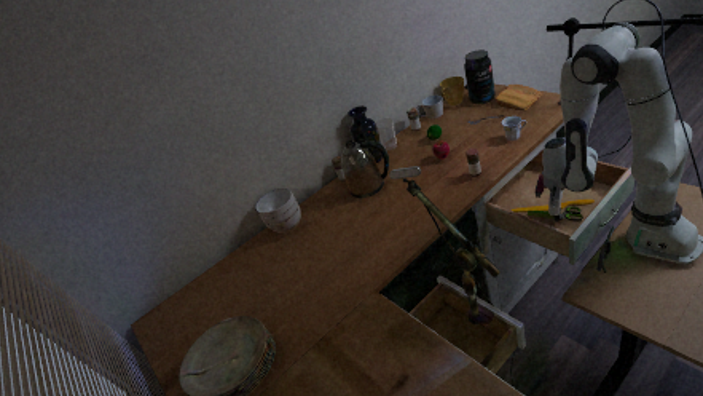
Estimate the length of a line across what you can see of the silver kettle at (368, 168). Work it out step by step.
True size ≈ 19.4 cm
Endpoints: (344, 176), (388, 162)
Size in pixels = sqrt((388 - 344)^2 + (176 - 162)^2) = 46 px
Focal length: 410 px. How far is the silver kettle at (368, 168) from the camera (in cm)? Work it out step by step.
Depth = focal length * true size / size in pixels = 410 * 19.4 / 46 = 172.9 cm
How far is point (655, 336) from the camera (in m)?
1.14
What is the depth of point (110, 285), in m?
1.42
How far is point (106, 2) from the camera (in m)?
1.16
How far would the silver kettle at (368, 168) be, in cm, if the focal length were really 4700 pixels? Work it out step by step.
Depth = focal length * true size / size in pixels = 4700 * 19.4 / 46 = 1982.2 cm
